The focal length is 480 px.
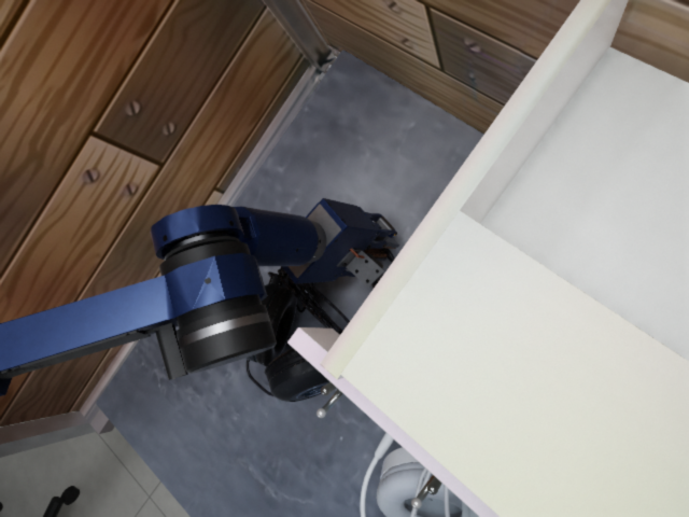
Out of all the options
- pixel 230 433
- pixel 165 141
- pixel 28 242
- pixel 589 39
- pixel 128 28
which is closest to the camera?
pixel 589 39

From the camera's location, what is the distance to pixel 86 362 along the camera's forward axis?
0.80m

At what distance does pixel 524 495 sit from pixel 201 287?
21.3cm

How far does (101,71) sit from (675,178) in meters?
0.54

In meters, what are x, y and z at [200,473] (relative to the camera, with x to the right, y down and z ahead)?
(-0.212, 0.317, 0.713)

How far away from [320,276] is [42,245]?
359 millimetres

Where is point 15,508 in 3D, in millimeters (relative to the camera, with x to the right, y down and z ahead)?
(-1198, 912, 1760)

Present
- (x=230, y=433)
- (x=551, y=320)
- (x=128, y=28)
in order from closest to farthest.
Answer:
1. (x=551, y=320)
2. (x=128, y=28)
3. (x=230, y=433)

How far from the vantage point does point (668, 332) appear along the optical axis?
0.28 m

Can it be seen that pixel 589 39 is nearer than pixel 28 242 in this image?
Yes

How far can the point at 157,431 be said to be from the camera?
29.39 inches

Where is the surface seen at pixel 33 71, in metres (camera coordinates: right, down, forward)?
(-0.303, -0.182, 0.472)

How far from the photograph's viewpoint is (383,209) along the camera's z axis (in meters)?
0.68

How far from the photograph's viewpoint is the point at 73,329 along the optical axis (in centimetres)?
30.4

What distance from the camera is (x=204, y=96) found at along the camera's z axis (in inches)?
26.25

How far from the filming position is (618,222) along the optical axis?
291mm

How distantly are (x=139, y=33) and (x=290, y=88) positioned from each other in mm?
308

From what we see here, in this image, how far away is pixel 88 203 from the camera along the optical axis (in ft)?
2.02

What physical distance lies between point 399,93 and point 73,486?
1739 mm

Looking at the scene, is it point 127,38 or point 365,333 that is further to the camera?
point 127,38

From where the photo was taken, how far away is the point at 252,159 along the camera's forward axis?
0.82m

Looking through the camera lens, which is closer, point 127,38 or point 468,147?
point 127,38

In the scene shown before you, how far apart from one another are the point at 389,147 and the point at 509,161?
442 millimetres
